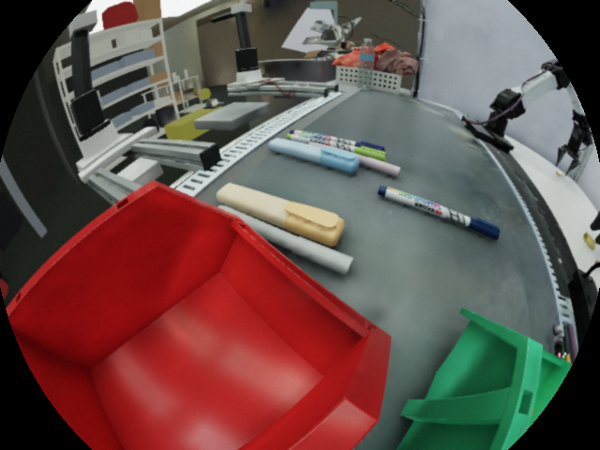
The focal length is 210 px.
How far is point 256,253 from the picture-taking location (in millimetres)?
124

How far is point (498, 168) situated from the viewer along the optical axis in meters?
0.270

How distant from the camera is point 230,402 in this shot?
7.9 centimetres

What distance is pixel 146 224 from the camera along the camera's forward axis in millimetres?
83

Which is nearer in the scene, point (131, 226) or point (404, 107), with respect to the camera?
point (131, 226)

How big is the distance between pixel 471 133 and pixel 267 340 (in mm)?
648

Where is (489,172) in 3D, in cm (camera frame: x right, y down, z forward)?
(33.1, -9.2, 25.4)

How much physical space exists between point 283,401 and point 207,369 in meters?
0.045

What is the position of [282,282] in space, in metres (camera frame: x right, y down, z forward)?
(-0.009, 0.032, 0.112)

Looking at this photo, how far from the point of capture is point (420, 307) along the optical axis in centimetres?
11.7

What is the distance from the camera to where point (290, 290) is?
10.9cm

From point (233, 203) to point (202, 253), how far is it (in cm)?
6.8

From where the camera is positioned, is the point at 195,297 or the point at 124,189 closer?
the point at 195,297

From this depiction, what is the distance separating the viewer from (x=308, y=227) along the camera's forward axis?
15.0cm

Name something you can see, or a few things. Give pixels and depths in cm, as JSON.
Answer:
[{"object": "white marker", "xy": [456, 216], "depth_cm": 16.3}, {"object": "orange highlighter", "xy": [273, 213], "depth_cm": 16.1}, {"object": "dusty pink clothes", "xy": [397, 60], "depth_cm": 57.9}, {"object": "light grey cylinder", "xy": [314, 248], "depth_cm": 13.8}, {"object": "white basket", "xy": [382, 88], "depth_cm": 67.4}, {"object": "orange clothes", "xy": [354, 59], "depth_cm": 64.6}]

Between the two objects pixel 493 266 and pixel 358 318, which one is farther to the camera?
pixel 493 266

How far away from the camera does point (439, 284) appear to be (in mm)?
128

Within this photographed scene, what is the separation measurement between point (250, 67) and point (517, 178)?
2.577ft
